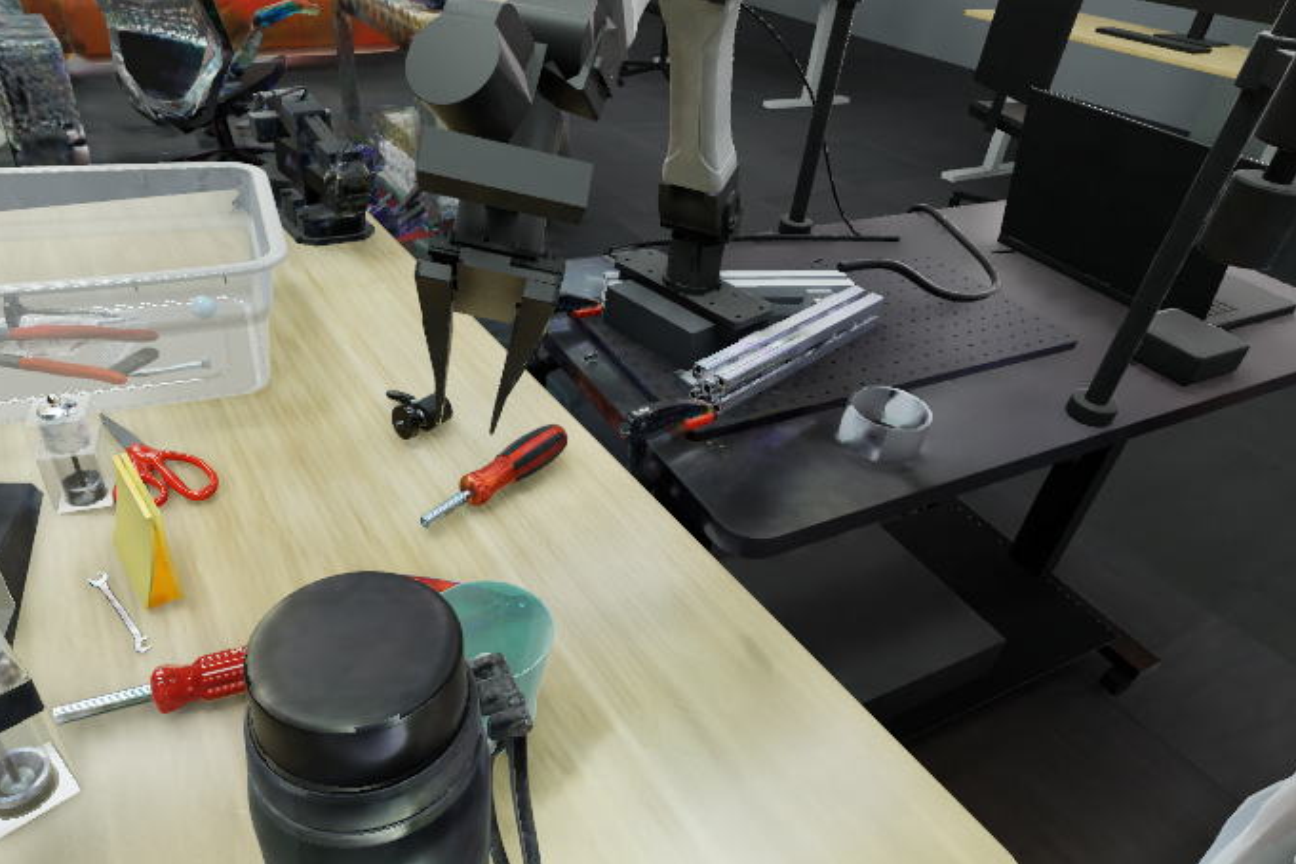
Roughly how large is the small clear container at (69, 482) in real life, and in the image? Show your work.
Actual size ≈ 9.2 cm
Opposite edges: (52, 394), (86, 509)
Size in the image = sqrt((86 - 52)^2 + (509 - 394)^2) = 120 px
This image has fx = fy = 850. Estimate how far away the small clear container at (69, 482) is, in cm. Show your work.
Distance = focal length * actual size / size in the image = 850 * 9.2 / 120 = 65.2 cm
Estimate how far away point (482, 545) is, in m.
0.648
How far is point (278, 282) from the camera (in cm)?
97.5
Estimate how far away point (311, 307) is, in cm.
93.4
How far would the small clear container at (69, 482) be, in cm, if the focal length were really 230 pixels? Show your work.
Distance = focal length * actual size / size in the image = 230 * 9.2 / 120 = 17.6 cm
